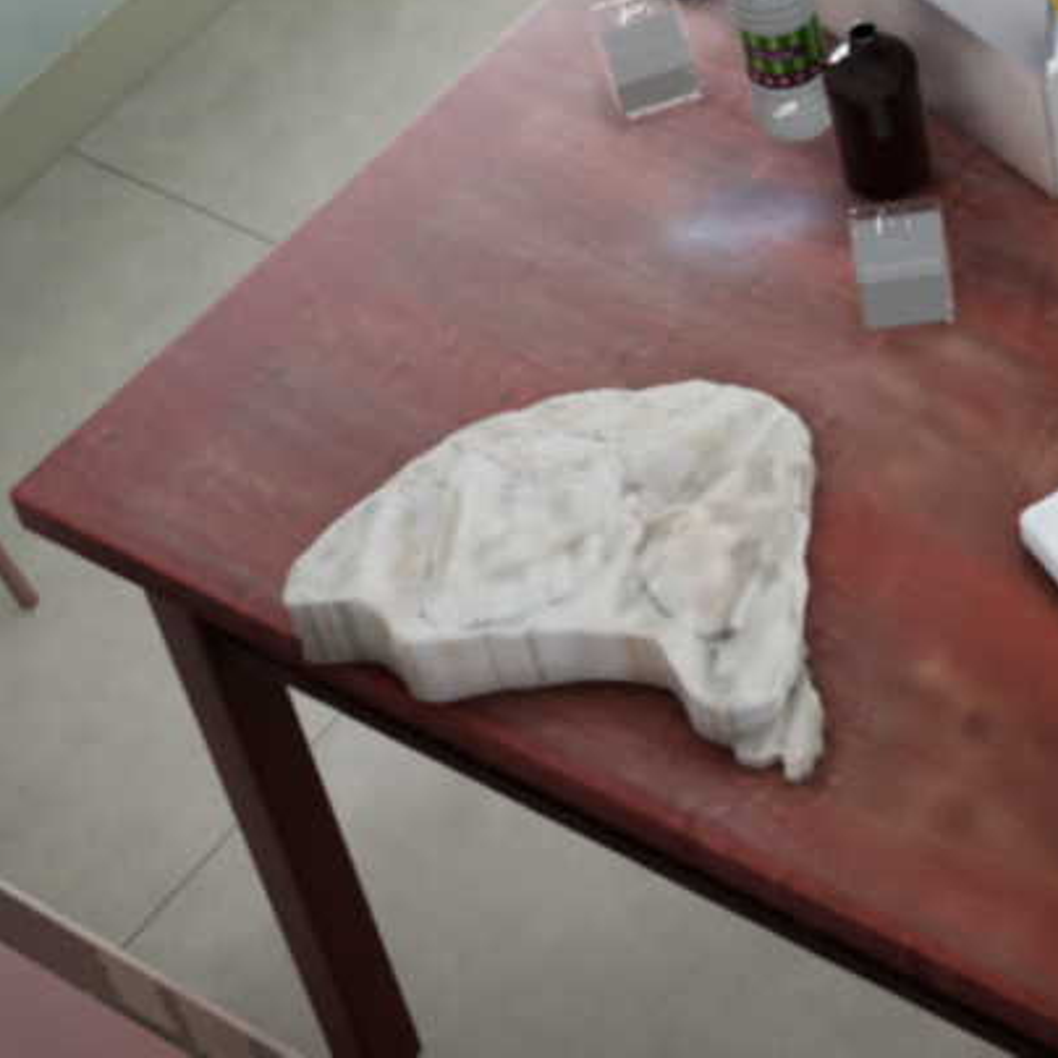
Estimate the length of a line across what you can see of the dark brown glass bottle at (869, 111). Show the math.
Physical size: about 7.2 cm
Edges: (830, 120), (923, 101)
Apparent size = sqrt((923 - 830)^2 + (120 - 101)^2) = 95 px
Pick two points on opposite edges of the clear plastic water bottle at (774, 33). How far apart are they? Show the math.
Physical size: about 6.0 cm
Edges: (741, 39), (819, 25)
Apparent size = sqrt((819 - 741)^2 + (39 - 25)^2) = 79 px
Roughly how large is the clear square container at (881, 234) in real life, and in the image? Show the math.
Physical size: about 9.6 cm
Edges: (892, 202), (910, 327)
Apparent size = sqrt((910 - 892)^2 + (327 - 202)^2) = 126 px
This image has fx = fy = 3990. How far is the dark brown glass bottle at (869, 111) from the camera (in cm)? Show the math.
Distance = focal length * physical size / apparent size = 3990 * 7.2 / 95 = 302.4 cm
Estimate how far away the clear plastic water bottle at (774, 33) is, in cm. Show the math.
Distance = focal length * physical size / apparent size = 3990 * 6.0 / 79 = 303.0 cm
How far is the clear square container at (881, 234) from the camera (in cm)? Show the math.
Distance = focal length * physical size / apparent size = 3990 * 9.6 / 126 = 304.0 cm
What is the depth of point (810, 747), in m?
2.664
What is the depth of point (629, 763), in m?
2.682
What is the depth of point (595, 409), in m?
2.895
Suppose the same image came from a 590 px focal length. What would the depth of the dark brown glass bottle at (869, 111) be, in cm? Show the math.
Distance = focal length * physical size / apparent size = 590 * 7.2 / 95 = 44.7 cm
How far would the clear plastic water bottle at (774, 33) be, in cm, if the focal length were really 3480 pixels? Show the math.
Distance = focal length * physical size / apparent size = 3480 * 6.0 / 79 = 264.3 cm
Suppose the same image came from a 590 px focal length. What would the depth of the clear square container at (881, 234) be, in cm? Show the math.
Distance = focal length * physical size / apparent size = 590 * 9.6 / 126 = 45.0 cm
